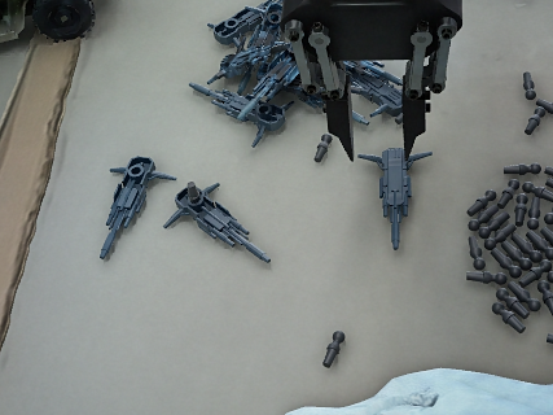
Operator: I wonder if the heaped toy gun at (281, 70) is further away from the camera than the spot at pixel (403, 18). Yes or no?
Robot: Yes.
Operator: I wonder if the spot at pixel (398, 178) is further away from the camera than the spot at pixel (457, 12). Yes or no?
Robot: Yes.
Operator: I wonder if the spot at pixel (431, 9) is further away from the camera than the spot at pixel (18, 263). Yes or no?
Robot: No.
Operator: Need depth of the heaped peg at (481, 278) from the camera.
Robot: 60.9 cm.
